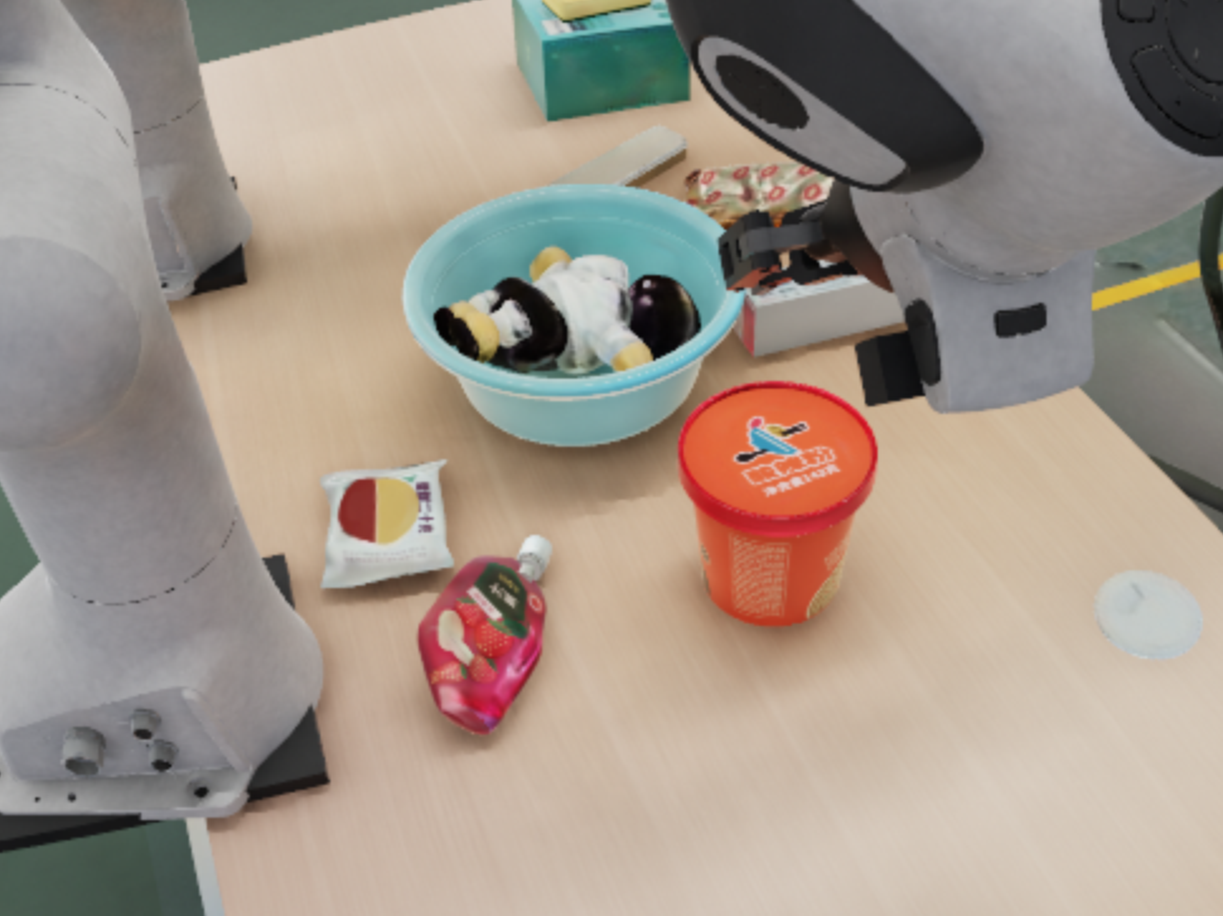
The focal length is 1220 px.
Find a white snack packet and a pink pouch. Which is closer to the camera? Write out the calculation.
White snack packet: pixel (389, 541), depth ~ 74.0 cm
Pink pouch: pixel (465, 627), depth ~ 66.1 cm
Depths: 66.1 < 74.0
Closer to the camera: pink pouch
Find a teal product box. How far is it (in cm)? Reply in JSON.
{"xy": [644, 51], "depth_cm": 120.3}
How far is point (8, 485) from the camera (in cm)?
48.6
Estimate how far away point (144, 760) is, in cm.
58.7
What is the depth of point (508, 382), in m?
0.757
